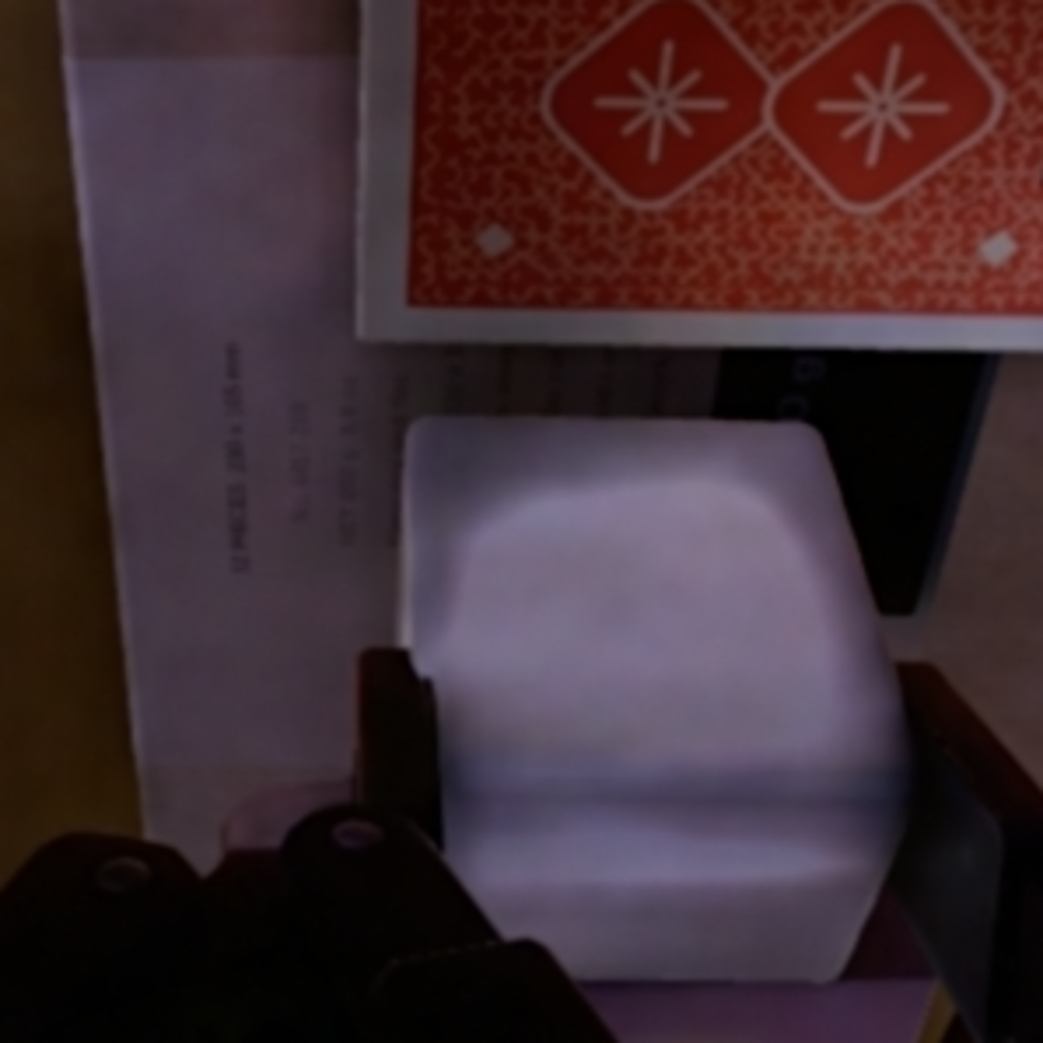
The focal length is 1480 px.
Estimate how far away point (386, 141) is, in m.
0.167
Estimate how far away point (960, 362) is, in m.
0.209
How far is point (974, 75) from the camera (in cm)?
16.3
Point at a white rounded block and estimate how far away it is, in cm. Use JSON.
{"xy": [754, 799], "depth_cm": 14.5}
